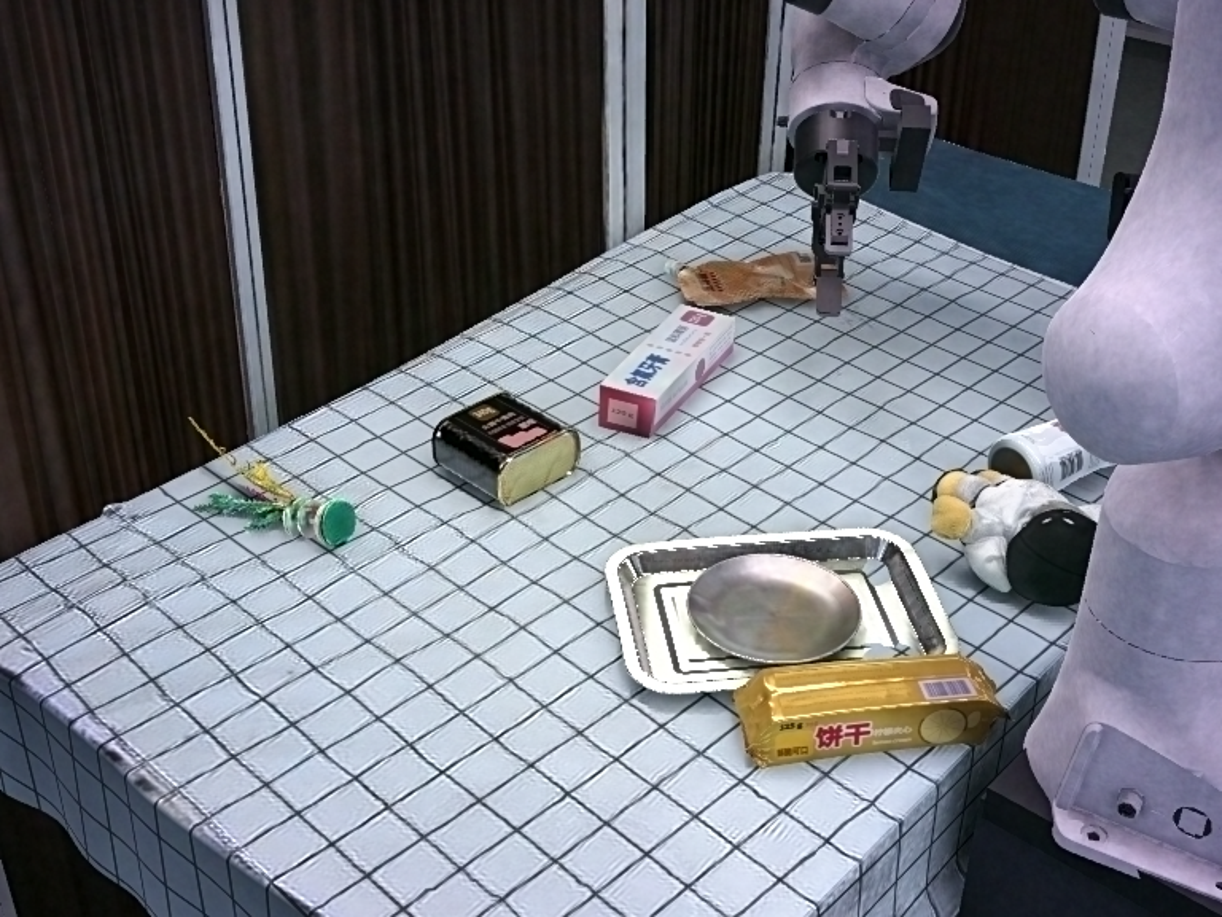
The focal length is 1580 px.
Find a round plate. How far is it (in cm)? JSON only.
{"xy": [820, 604], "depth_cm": 122.6}
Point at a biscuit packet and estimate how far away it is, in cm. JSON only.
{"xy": [813, 710], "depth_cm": 106.8}
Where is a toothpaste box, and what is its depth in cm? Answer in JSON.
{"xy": [688, 358], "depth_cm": 147.3}
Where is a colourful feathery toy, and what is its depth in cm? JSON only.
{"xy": [311, 519], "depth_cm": 129.3}
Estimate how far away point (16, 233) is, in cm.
119.9
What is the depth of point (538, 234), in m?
1.736
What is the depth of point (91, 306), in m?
1.307
